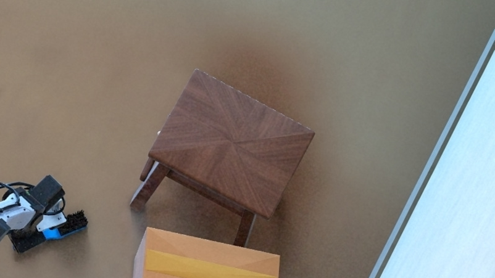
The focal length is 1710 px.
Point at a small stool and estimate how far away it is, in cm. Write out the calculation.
Location: (207, 122)
Opposite edges: (157, 134), (280, 199)
Apparent size = √((280 - 157)² + (199 - 134)²) = 139 px
Physical size ≈ 29.1 cm
Depth = focal length × physical size / apparent size = 1710 × 29.1 / 139 = 358.0 cm
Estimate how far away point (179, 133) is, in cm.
359.0
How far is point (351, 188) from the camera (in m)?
3.947
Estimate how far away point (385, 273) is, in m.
3.709
